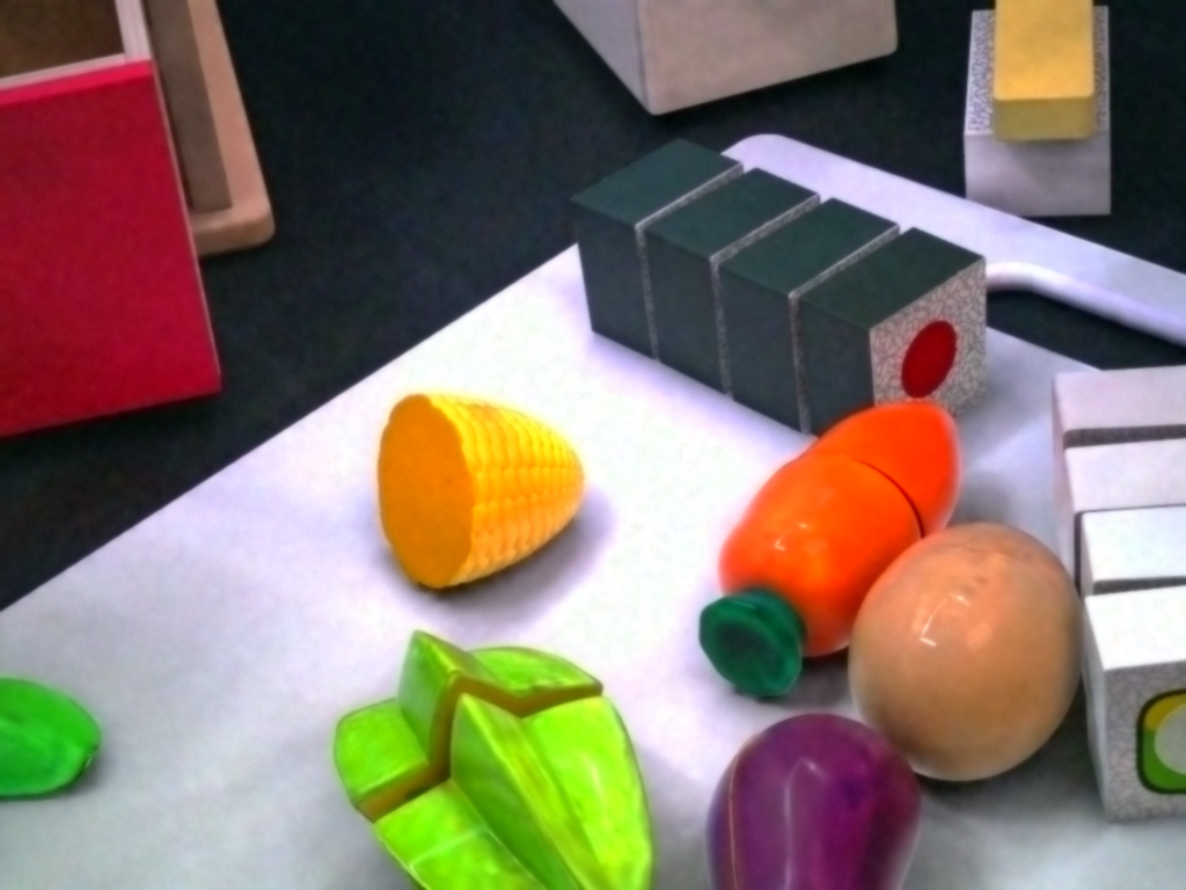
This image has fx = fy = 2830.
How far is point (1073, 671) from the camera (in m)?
0.515
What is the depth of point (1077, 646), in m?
0.518
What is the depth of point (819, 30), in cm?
76.2
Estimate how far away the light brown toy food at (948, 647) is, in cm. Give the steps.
Actual size ≈ 4.2 cm
Opposite edges: (876, 580), (1048, 740)
Size in pixels = √((1048 - 876)² + (740 - 580)²) = 235 px
Distance from the camera = focal length · actual size / size in pixels = 2830 · 4.2 / 235 = 50.6 cm
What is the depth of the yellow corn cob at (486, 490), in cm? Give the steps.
Actual size ≈ 4.4 cm
Opposite edges: (379, 490), (583, 490)
Size in pixels = 583 - 379 = 204 px
Distance from the camera = focal length · actual size / size in pixels = 2830 · 4.4 / 204 = 61.0 cm
